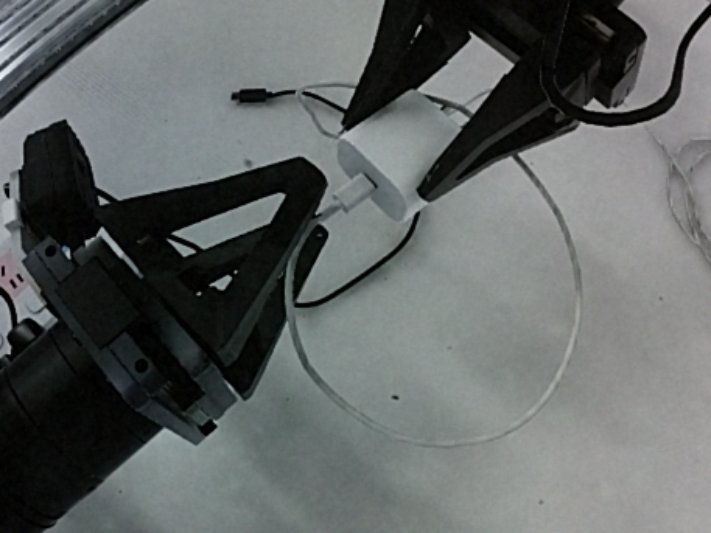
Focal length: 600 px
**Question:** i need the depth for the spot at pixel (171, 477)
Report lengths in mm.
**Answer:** 345

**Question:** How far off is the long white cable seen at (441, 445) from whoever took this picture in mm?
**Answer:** 210

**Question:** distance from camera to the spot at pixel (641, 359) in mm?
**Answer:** 393

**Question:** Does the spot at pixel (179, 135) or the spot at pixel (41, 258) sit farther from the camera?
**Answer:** spot at pixel (179, 135)

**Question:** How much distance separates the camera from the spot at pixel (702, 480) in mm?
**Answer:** 359

